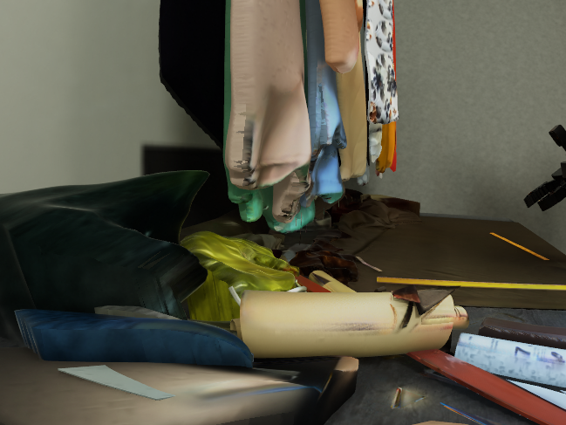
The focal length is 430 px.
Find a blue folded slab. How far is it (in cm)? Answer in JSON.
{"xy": [74, 333], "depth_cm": 33.1}
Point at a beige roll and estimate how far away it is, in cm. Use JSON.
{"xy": [260, 318], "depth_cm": 35.7}
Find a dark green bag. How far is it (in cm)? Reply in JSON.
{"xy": [60, 241], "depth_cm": 37.6}
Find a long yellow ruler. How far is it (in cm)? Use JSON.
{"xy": [548, 286], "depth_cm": 66.7}
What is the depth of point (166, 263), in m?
0.393
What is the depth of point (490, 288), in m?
0.693
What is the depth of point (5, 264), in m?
0.401
